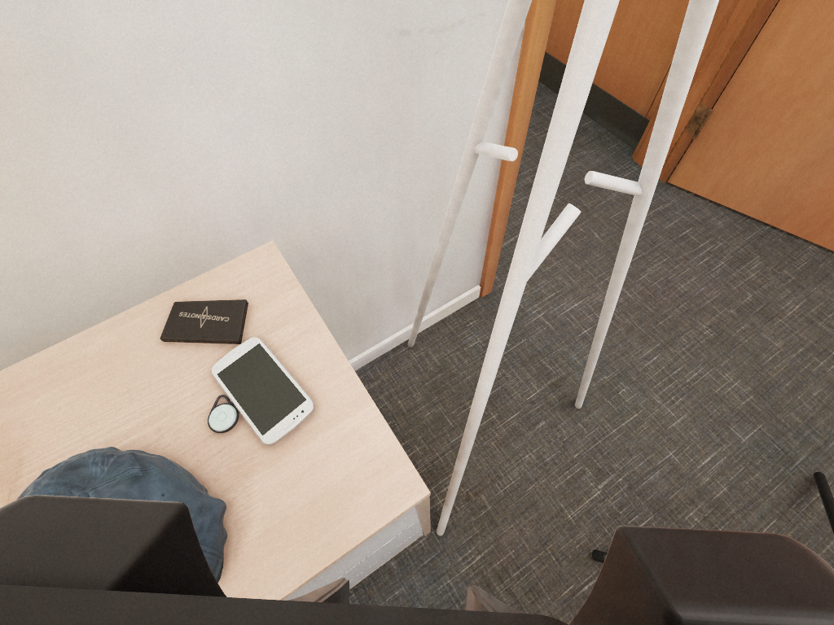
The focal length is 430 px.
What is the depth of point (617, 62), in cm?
154.7
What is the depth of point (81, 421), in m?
0.485
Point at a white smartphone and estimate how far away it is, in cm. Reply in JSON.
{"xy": [274, 398], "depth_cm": 48.2}
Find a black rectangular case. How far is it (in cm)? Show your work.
Location: (181, 323)
Edges: (166, 321), (245, 321)
Apparent span = 245 - 166 = 79 px
Actual span: about 10.0 cm
Distance from the camera = focal length * actual span / apparent span = 430 * 10.0 / 79 = 54.4 cm
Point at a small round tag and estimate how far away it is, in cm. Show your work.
Location: (229, 418)
Edges: (215, 432), (231, 402)
Apparent span = sqrt((231 - 215)^2 + (432 - 402)^2) = 34 px
Actual span: about 3.6 cm
Distance from the camera = focal length * actual span / apparent span = 430 * 3.6 / 34 = 45.5 cm
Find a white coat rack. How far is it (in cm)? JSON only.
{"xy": [547, 176], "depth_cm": 30.7}
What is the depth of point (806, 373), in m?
1.187
